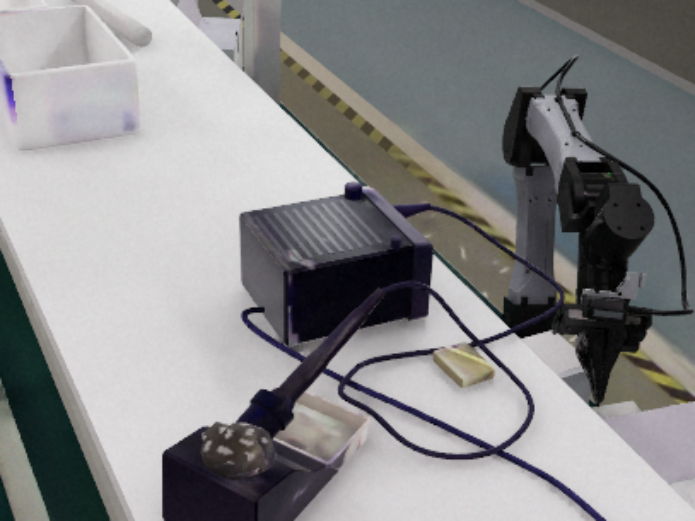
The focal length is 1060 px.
Depth reading at the white open container near <31, 94> (centimeters)? Return JSON.

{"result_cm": 114.1}

How much farther from the camera is the spot at <231, 366> than the black soldering iron stand near <236, 479> (centimeters)? Return JSON.

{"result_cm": 19.3}

Length of the straight line joining the black soldering iron stand near <236, 479> and the white open container near <31, 94> (centimeters)? Return JSON.

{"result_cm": 63.0}

What's the range from the camera to the yellow sponge near <460, 366> (centimeters)? Return JSON.

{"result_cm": 85.1}

Less than 300 centimetres between the lens and the spot at <118, 48>? Return JSON.

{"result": true}

What depth does the camera see the spot at <379, 409> at (centimeters)? Return JSON.

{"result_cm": 81.8}

Estimate the distance that separates the yellow sponge near <460, 366> and the spot at <212, 509>. (Unit: centimeters) Return JSON.

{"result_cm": 26.0}

What is the distance between the spot at <231, 366> and the spot at <379, 409>, measured point to point (centimeters)? Return JSON.

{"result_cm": 12.8}

